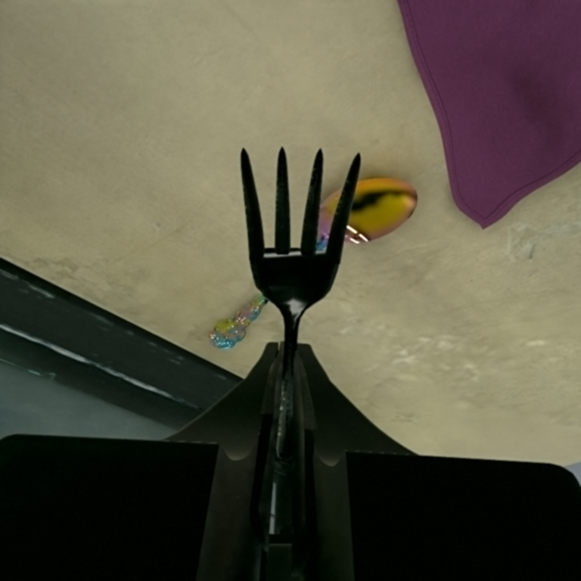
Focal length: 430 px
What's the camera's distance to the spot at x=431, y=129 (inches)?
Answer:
Somewhere near 8.4in.
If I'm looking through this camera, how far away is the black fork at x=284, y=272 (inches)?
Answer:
I'd estimate 4.6in.
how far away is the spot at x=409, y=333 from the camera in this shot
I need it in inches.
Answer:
Somewhere near 13.0in.
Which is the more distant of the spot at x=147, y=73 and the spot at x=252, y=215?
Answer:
It would be the spot at x=147, y=73.
